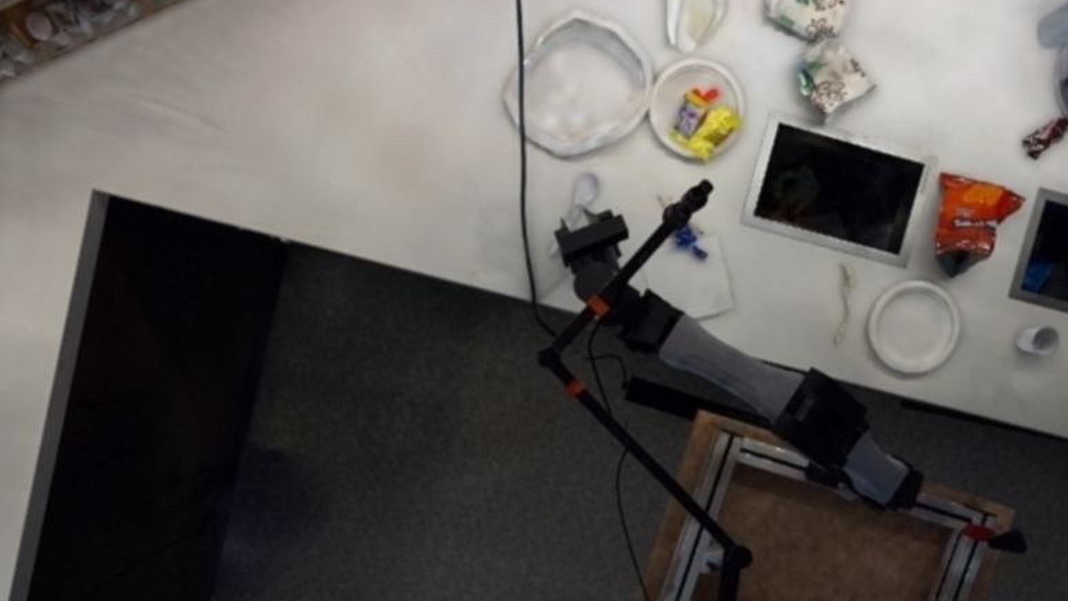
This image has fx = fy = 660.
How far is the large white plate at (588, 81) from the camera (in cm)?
95.1
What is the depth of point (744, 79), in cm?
104.7
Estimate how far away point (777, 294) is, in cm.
107.6
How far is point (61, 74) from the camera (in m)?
0.990
